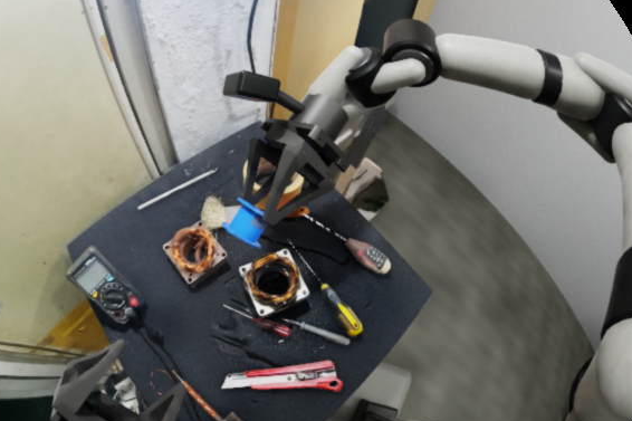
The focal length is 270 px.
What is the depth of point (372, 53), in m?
0.234
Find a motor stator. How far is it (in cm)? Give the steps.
Location: (211, 257)
Opposite edges: (179, 231), (211, 274)
Span in the image = √((211 - 179)² + (274 - 231)²) = 54 px
Real span ≈ 8.3 cm
Distance = focal length · real span / span in the image = 270 · 8.3 / 54 = 41.5 cm
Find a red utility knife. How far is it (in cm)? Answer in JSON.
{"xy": [326, 371], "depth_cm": 36.3}
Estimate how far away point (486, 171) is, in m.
1.417
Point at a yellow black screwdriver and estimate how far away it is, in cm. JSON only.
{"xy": [347, 319], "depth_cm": 38.4}
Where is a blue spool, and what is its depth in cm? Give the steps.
Location: (255, 226)
Opposite edges: (239, 238), (258, 209)
Span in the image = √((258 - 239)² + (238 - 209)²) = 35 px
Real span ≈ 3.6 cm
Distance = focal length · real span / span in the image = 270 · 3.6 / 35 = 27.8 cm
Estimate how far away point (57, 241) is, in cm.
39.4
